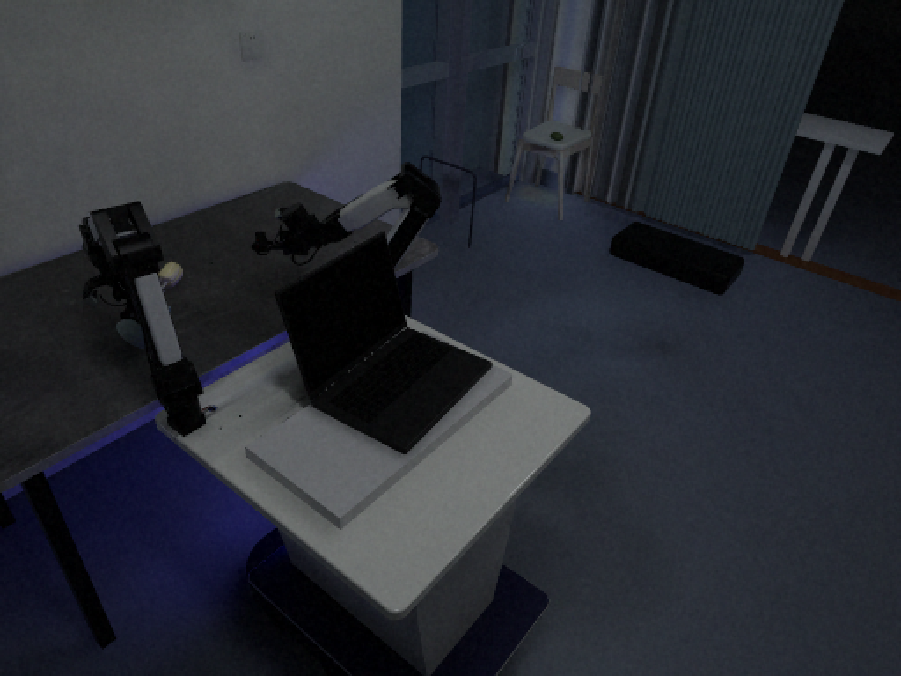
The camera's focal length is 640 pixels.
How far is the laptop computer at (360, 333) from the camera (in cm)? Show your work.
Real size ≈ 41.1 cm
Endpoints: (310, 271), (434, 424)
Size in pixels = √((434 - 310)² + (424 - 271)²) = 197 px
Distance from the camera = focal length × real size / size in pixels = 640 × 41.1 / 197 = 133.5 cm
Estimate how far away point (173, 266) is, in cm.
179.9
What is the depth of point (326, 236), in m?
1.583
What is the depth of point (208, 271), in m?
1.875
